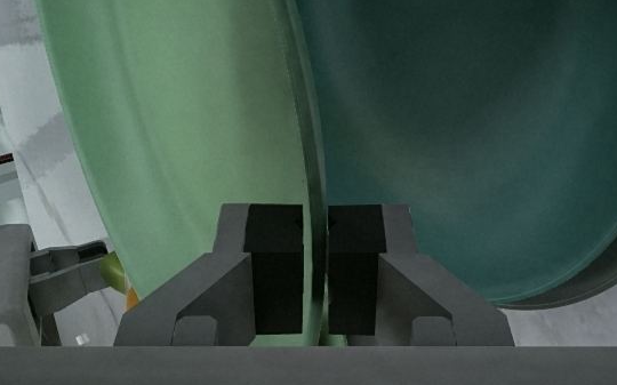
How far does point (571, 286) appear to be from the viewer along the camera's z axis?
0.232 m

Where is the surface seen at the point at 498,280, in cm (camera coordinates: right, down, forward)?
(5.7, 2.6, 24.6)

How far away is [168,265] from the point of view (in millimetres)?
262

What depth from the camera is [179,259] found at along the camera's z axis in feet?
0.846

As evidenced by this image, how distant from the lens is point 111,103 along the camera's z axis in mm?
275

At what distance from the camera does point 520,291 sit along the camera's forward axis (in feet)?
0.774

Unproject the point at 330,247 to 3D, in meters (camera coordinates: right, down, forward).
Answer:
(0.004, 0.009, 0.135)

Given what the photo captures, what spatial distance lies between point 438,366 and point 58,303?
41.9 cm

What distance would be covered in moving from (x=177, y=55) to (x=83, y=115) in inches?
2.88

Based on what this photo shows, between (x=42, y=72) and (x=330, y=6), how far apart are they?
1.292ft

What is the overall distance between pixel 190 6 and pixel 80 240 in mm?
516

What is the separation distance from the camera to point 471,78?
0.812 ft

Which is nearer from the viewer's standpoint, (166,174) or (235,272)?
(235,272)

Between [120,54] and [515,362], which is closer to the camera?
[515,362]

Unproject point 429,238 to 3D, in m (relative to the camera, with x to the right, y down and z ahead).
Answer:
(0.040, 0.015, 0.274)

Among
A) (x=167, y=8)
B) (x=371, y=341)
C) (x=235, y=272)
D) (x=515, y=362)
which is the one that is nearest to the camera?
(x=515, y=362)

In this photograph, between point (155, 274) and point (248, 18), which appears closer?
point (248, 18)

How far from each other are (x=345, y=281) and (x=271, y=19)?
0.060 metres

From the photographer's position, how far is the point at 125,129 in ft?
0.897

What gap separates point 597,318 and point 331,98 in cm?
11.8

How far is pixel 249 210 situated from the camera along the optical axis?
0.474ft

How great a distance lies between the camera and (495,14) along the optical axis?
233 millimetres

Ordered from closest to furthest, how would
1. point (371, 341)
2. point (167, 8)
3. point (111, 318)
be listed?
point (167, 8)
point (371, 341)
point (111, 318)
